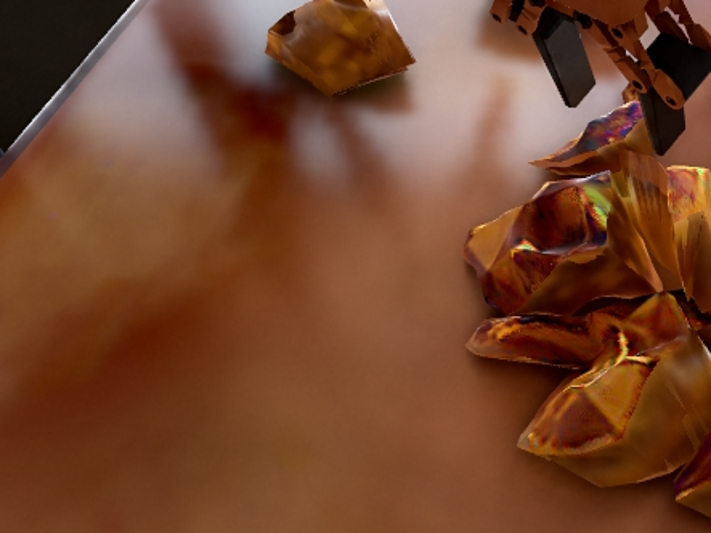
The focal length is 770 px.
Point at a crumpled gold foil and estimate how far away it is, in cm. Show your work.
Pixel: (349, 32)
Edge pixels: (292, 70), (393, 17)
Size in the image = sqrt((393 - 292)^2 + (70 - 17)^2) = 114 px
Real size ≈ 7.9 cm
Distance from the camera = focal length * real size / size in the image = 770 * 7.9 / 114 = 53.4 cm
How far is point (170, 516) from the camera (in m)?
0.34
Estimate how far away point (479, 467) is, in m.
0.34
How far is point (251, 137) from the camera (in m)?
0.49
